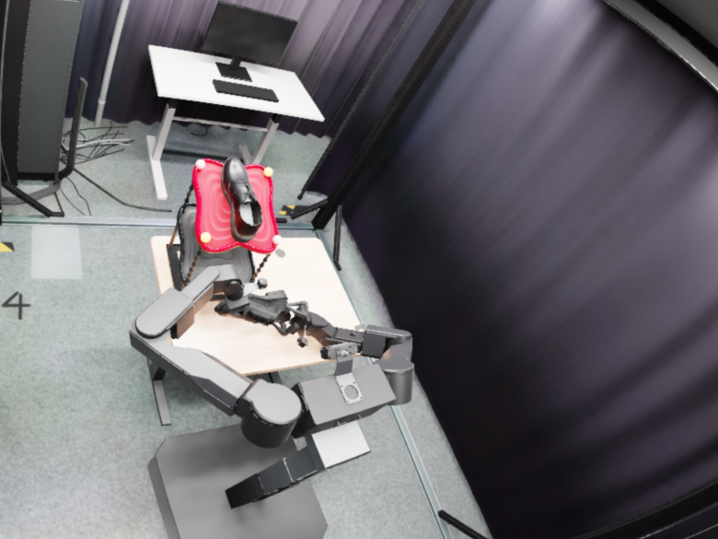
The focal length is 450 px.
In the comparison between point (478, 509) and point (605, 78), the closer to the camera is point (605, 78).
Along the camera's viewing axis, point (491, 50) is 2.3m out.
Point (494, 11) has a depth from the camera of 2.1m.
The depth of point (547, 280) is 2.1m.
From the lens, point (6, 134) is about 1.7m away.
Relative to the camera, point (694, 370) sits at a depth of 1.5m.
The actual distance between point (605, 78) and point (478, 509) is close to 2.4m.
